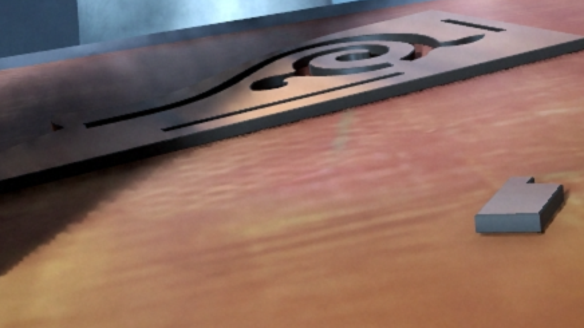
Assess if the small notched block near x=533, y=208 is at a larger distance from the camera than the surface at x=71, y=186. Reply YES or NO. NO.
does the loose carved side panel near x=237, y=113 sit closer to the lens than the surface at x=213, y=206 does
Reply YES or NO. NO.
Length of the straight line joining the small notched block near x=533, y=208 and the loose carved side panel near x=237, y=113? 10.1 cm.
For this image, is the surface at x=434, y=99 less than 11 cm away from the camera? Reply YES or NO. NO.
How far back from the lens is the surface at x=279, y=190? 17.9 cm.
